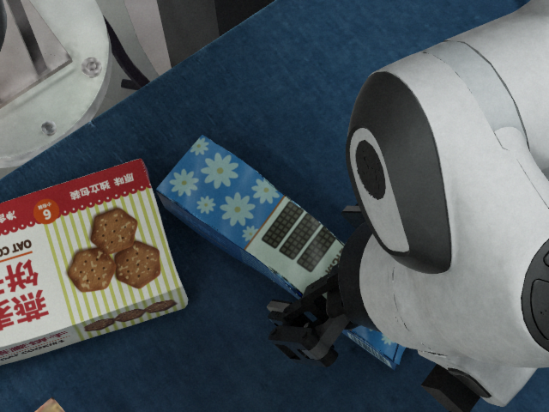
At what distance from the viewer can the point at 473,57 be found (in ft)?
2.883

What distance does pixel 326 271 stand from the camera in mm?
1156

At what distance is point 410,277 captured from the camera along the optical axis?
0.937 metres

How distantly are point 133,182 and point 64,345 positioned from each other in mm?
125

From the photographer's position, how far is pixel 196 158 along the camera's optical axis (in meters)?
1.185

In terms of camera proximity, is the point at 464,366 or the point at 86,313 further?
the point at 86,313

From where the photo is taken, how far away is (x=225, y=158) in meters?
1.185

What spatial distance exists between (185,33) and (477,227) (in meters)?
0.897

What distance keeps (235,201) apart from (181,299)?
0.078m

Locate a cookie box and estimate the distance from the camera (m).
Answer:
[66, 256], 1.164 m

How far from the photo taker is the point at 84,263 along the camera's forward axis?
116.1 centimetres

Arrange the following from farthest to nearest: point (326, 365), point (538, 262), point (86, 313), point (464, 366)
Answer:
point (86, 313) > point (326, 365) > point (464, 366) > point (538, 262)

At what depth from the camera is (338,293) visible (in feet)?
3.494

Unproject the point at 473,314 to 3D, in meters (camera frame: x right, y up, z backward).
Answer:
(0.103, -0.056, -0.872)

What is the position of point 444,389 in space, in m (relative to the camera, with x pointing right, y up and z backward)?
(0.103, -0.110, -1.017)

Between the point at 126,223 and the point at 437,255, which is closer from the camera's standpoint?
the point at 437,255

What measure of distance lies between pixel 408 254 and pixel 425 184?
43 mm

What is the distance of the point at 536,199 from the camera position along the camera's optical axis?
84.9 centimetres
